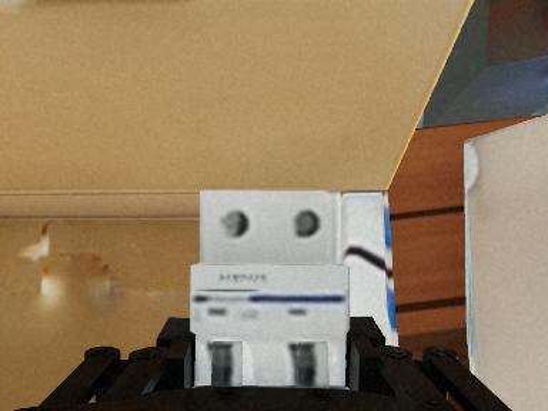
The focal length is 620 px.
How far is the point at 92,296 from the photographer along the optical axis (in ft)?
1.004

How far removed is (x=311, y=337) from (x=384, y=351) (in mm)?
21

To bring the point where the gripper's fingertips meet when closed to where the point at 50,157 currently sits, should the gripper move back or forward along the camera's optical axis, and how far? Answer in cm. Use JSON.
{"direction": "forward", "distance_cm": 2.6}

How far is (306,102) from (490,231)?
15.4 cm

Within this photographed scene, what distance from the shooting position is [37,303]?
12.02 inches

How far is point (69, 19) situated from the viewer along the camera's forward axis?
0.438ft

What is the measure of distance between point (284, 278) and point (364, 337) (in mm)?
23

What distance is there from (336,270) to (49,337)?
20.4 cm

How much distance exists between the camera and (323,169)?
0.201m

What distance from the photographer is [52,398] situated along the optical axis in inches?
4.46

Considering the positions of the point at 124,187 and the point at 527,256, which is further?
the point at 527,256

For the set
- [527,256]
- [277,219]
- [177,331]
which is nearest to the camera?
[177,331]

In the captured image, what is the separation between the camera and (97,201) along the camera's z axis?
23.7cm

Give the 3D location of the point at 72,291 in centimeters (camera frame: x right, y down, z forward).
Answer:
(-10.1, 4.3, 30.6)

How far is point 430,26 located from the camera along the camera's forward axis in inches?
5.44

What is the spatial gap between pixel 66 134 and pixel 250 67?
0.062 metres

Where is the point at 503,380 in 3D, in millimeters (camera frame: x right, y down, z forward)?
(99, 76, 270)

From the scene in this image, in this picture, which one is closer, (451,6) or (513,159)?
(451,6)

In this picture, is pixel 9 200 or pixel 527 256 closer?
pixel 9 200

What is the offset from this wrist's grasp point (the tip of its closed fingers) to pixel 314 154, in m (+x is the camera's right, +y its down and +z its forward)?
(0.014, -0.053, 0.027)

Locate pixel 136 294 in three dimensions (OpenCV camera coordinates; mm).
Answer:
(-69, 44, 307)

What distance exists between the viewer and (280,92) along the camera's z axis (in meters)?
0.161

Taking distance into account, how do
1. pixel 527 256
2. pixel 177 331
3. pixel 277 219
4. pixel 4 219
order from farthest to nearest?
pixel 4 219 → pixel 527 256 → pixel 277 219 → pixel 177 331

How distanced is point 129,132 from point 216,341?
67mm

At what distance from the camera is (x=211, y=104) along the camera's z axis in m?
0.166

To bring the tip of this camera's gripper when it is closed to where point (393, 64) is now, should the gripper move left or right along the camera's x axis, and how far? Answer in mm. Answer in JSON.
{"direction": "right", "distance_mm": 30}

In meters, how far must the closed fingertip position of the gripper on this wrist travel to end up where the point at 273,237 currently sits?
0.029
